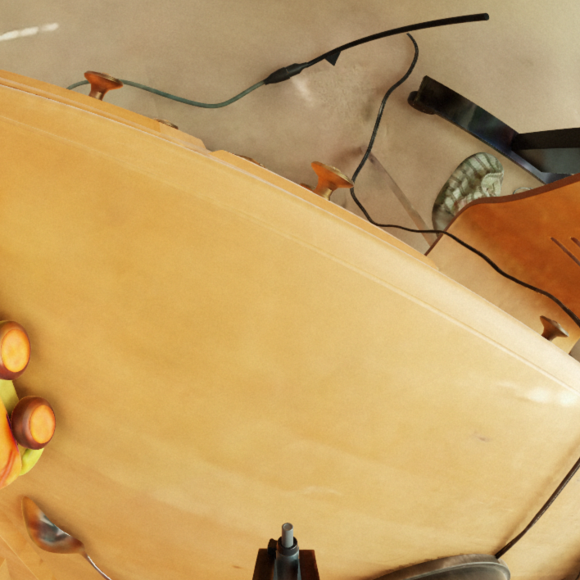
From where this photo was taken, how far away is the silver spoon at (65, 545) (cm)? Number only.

18.7

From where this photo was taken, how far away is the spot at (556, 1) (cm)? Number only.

65.8

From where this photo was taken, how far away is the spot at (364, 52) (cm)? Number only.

74.3

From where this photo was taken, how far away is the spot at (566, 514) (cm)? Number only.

20.6

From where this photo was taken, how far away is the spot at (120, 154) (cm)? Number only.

13.6

